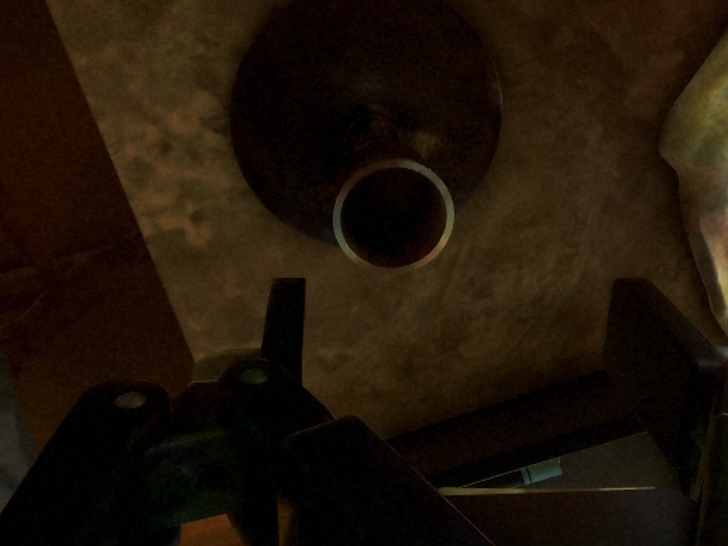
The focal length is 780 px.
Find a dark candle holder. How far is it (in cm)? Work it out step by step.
Pixel: (360, 64)
Edges: (247, 50), (485, 177)
Apparent size = sqrt((485 - 247)^2 + (177 - 50)^2) = 270 px
Physical size: about 9.3 cm
Distance = focal length * physical size / apparent size = 780 * 9.3 / 270 = 26.9 cm
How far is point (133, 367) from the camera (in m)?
0.977
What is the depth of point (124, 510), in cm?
11.8
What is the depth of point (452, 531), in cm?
8.4
